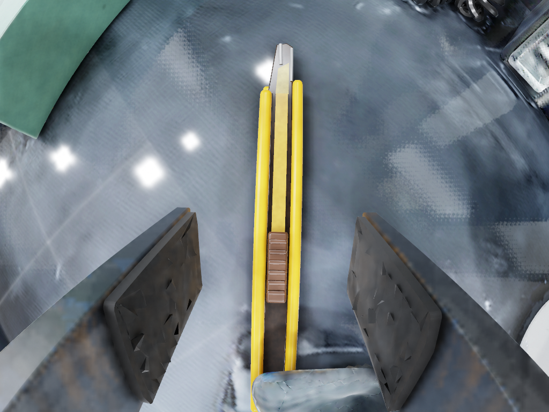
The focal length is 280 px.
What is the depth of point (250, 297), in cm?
10.1
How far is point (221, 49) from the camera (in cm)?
11.3
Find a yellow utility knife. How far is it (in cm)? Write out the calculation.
Pixel: (285, 157)
Endpoints: (254, 227), (301, 228)
Size in pixels = √((301 − 254)² + (228 − 227)²) = 47 px
Physical size ≈ 1.6 cm
Depth = focal length × physical size / size in pixels = 280 × 1.6 / 47 = 9.5 cm
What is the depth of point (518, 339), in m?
0.10
